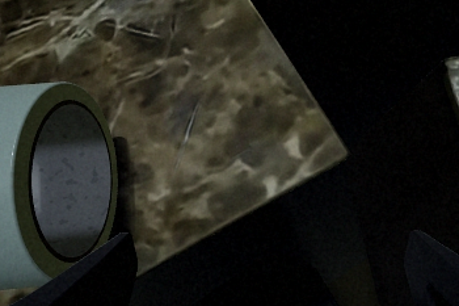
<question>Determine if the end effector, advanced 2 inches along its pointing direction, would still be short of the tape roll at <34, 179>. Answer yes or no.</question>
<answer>Yes.</answer>
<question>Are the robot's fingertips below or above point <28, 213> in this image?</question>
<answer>Below.</answer>
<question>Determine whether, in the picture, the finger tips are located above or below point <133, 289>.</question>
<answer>Above.</answer>
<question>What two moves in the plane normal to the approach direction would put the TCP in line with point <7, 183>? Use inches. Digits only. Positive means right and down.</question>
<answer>-3.9, -0.2</answer>
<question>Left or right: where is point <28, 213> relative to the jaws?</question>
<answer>left</answer>
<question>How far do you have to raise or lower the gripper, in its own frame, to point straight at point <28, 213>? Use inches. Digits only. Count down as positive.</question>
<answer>0.4</answer>
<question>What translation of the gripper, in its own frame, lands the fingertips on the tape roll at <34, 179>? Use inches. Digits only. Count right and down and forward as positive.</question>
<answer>-5.7, 1.7, 3.9</answer>
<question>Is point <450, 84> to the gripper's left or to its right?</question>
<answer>right</answer>
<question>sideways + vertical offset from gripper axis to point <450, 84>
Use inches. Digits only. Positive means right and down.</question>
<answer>9.0, 2.6</answer>
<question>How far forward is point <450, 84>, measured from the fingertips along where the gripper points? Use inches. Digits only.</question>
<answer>13.1</answer>
